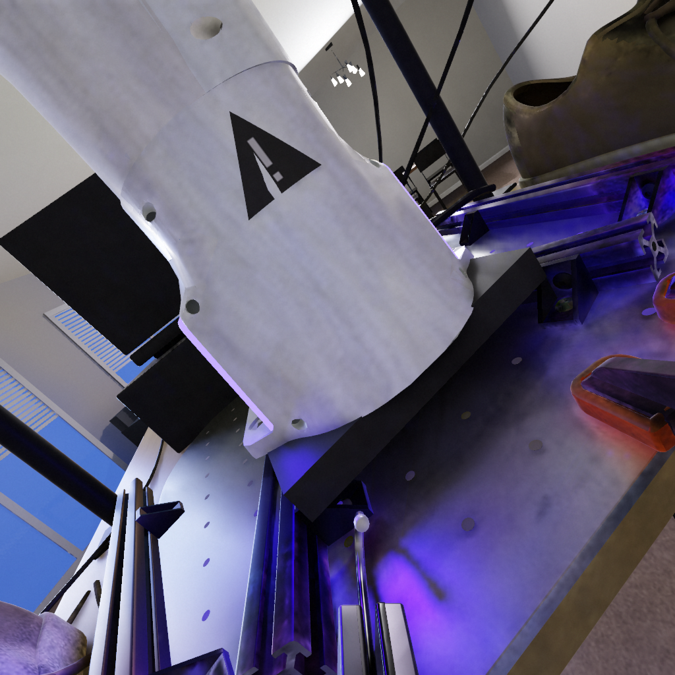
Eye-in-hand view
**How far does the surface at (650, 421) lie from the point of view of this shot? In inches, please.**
4.3

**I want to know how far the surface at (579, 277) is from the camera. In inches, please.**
7.0

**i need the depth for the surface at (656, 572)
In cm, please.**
73.7

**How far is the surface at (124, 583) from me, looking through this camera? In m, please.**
0.212

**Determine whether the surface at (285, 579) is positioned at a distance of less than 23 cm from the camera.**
yes

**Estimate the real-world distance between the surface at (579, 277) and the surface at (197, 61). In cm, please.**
19.3

